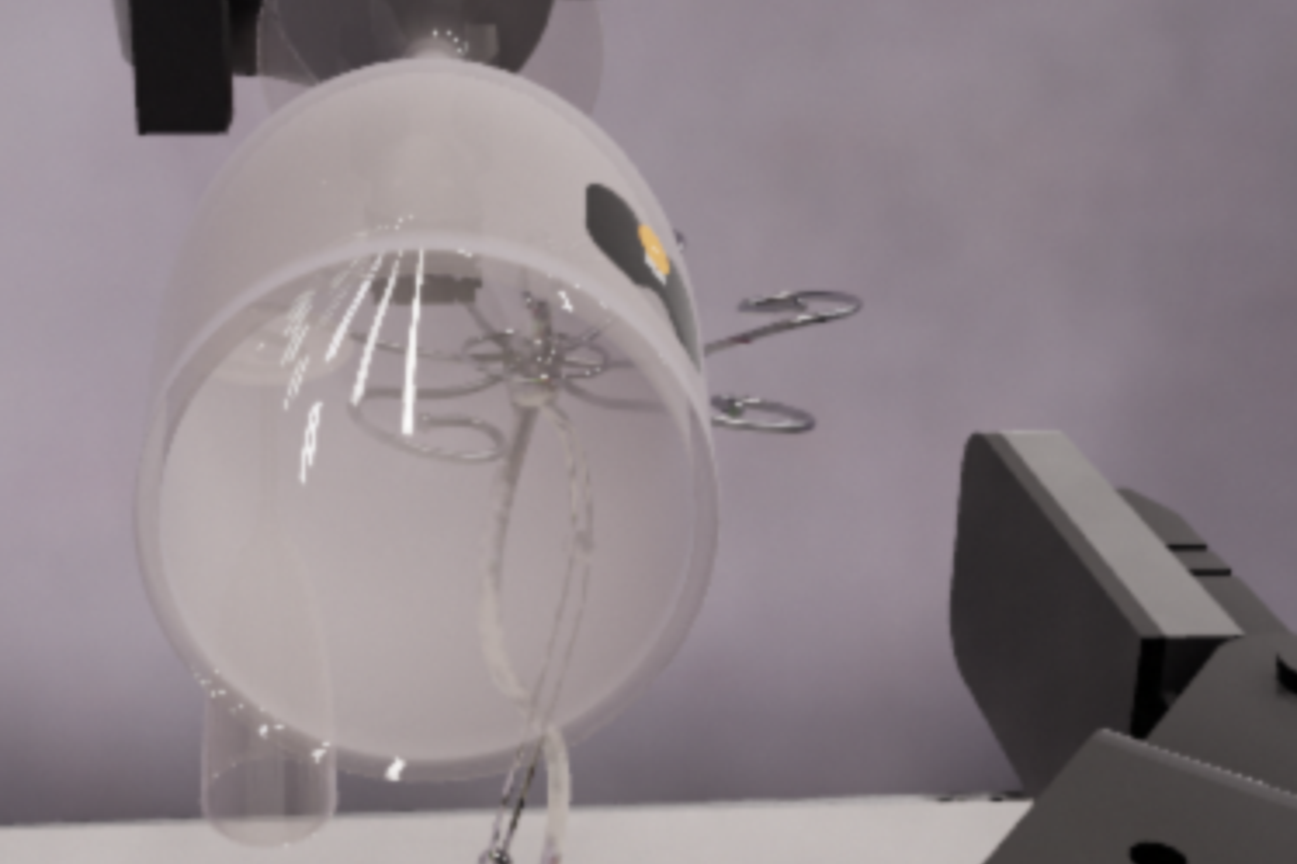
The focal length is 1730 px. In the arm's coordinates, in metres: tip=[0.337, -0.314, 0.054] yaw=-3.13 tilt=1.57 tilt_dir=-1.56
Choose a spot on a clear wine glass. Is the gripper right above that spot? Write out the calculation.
Clear wine glass: pixel (397, 345)
Spot straight below the gripper: (455, 728)
Error right in the picture ≈ -0.007 m
Error up in the picture ≈ 0.084 m
Picture right, in the arm's axes = (cos(yaw), sin(yaw)) = (cos(-3.13), sin(-3.13)) = (-1.000, -0.012)
Picture up, in the arm's axes = (-sin(yaw), cos(yaw)) = (0.012, -1.000)
Move = error right × picture right + error up × picture up = -0.007 × (-1.000, -0.012) + 0.084 × (0.012, -1.000) = (0.008, -0.084) m
New position = tip + move = (0.337, -0.314) + (0.008, -0.084) = (0.345, -0.398) m
Distance to move = √(0.008² + (-0.084)²) = 0.084 m
Lined up (within 0.02 m)? 0.084 ≥ 0.02, so no
